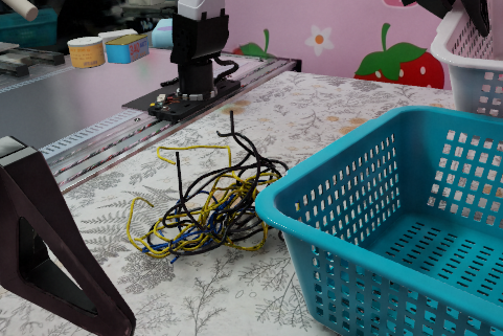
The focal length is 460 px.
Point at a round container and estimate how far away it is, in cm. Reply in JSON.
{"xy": [85, 48], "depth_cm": 104.9}
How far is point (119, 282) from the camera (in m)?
0.419
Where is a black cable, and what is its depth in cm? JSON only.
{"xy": [207, 175], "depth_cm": 43.2}
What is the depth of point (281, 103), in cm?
79.7
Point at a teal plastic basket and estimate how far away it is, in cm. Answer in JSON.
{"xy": [415, 177], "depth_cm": 46.2}
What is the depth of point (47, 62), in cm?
114.4
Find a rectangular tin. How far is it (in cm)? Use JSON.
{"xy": [132, 43], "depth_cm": 107.8}
